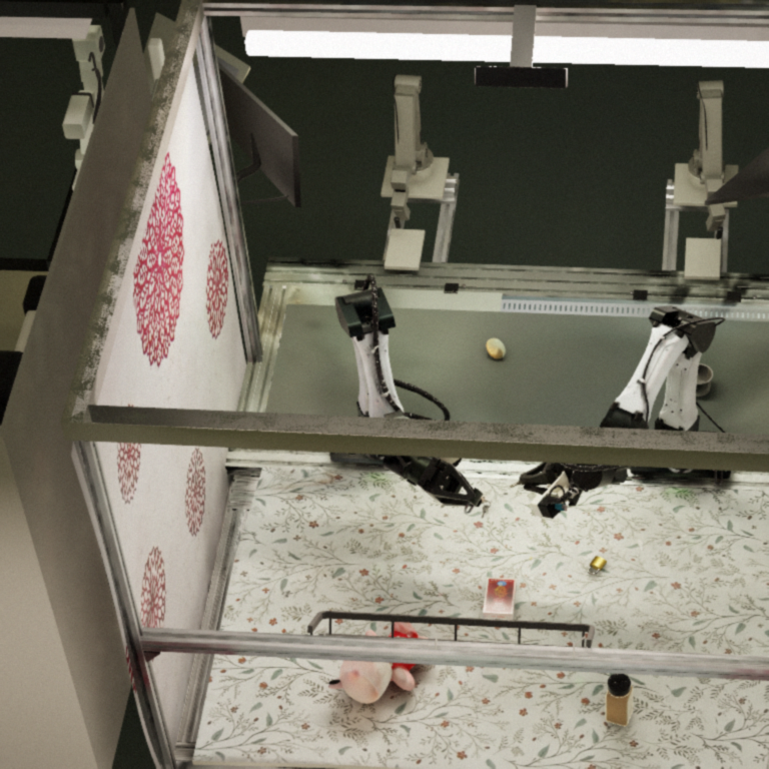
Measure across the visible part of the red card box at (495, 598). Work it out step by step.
Actual size ≈ 6.0 cm
Edge pixels: (484, 597), (515, 600)
Size in the image = √((515 - 484)² + (600 - 597)²) = 31 px
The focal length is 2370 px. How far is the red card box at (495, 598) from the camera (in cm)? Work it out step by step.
Distance = focal length × actual size / size in the image = 2370 × 6.0 / 31 = 458.7 cm
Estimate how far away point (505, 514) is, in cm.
471.2
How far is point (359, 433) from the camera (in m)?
3.58
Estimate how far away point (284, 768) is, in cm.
435.3
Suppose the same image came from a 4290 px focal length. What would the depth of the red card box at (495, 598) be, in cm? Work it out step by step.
Distance = focal length × actual size / size in the image = 4290 × 6.0 / 31 = 830.3 cm
